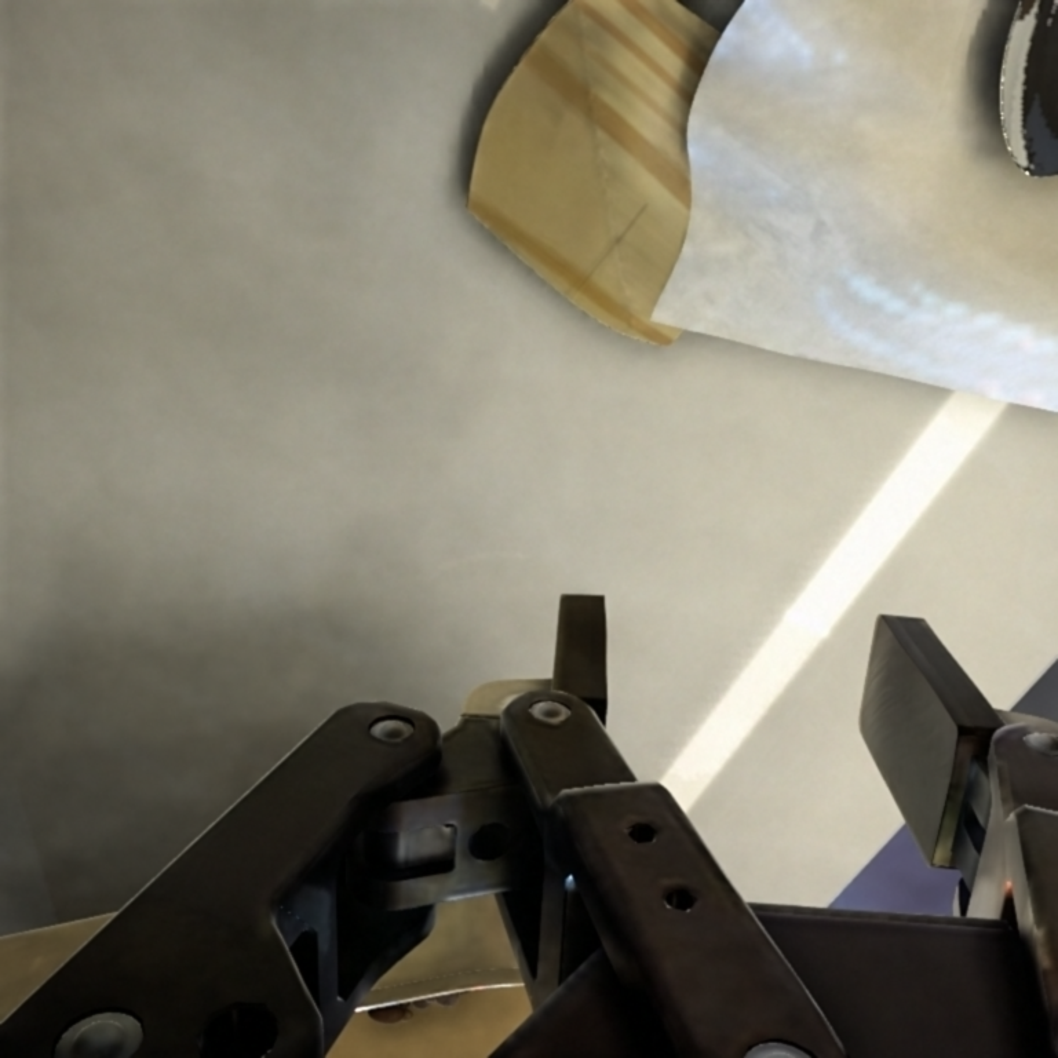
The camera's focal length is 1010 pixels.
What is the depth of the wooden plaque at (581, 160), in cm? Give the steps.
Actual size: about 4.8 cm
Endpoints: (476, 147), (691, 175)
Size in pixels = sqrt((691 - 476)^2 + (175 - 147)^2) = 217 px
Depth = focal length * actual size / size in pixels = 1010 * 4.8 / 217 = 22.3 cm
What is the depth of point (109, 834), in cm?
33.3
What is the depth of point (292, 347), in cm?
25.5
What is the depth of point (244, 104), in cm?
22.8
